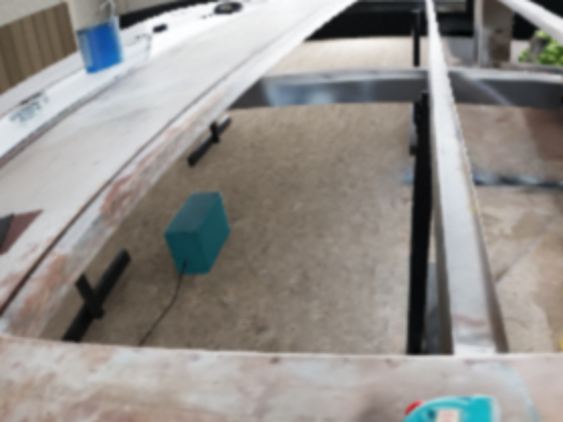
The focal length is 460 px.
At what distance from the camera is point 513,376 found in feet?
0.830

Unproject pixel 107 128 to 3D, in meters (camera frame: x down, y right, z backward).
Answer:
(-0.172, -0.357, -0.890)

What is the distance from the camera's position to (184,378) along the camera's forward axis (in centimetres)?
31.0

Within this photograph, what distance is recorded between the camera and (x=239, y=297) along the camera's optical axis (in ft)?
6.114

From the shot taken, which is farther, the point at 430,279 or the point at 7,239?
the point at 430,279

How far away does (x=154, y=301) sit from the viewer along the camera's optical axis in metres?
1.956

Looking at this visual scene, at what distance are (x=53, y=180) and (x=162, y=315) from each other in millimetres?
1252

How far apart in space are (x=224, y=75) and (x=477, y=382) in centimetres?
94.6

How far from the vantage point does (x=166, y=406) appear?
292 mm

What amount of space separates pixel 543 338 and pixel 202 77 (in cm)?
136.2

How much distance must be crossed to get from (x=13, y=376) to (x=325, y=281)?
1565 mm

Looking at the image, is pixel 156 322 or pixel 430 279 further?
pixel 156 322

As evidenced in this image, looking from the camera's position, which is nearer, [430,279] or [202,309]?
[430,279]

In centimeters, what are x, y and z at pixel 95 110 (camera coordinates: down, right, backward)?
(-25.3, -46.4, -106.5)

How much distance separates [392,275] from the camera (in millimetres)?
1797

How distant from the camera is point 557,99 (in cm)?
93.1

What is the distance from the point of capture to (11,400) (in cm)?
32.2

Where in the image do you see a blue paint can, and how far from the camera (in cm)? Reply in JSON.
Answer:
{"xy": [99, 49], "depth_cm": 149.0}
